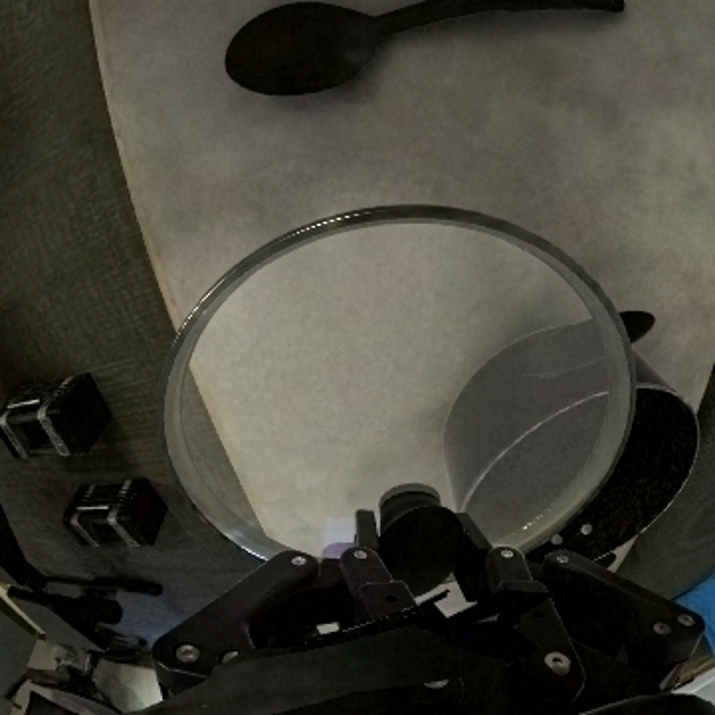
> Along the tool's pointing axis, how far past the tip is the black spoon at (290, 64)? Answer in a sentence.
The approach-axis offset between the TCP and the black spoon at (290, 64) is 6.0 centimeters.
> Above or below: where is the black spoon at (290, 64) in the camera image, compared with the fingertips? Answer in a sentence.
The black spoon at (290, 64) appears above the fingertips in the camera image.
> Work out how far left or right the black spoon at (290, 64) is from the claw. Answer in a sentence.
Measured sideways from the fingers, the position of the black spoon at (290, 64) is 6.2 centimeters to the left.
